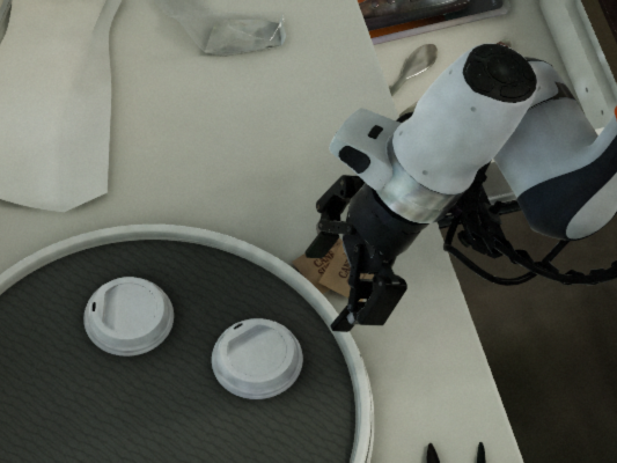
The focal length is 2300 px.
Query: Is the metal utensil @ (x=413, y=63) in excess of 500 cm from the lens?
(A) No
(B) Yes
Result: A
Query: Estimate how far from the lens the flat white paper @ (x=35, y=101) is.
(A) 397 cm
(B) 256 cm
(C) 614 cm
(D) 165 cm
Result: B
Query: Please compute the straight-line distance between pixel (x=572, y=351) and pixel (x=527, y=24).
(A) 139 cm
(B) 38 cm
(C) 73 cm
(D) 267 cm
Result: C
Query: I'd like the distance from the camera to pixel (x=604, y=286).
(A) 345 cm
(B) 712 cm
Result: A
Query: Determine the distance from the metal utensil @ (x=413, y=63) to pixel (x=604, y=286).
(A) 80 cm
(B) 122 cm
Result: A
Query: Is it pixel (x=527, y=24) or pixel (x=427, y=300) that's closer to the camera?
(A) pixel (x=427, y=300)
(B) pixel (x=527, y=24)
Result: A
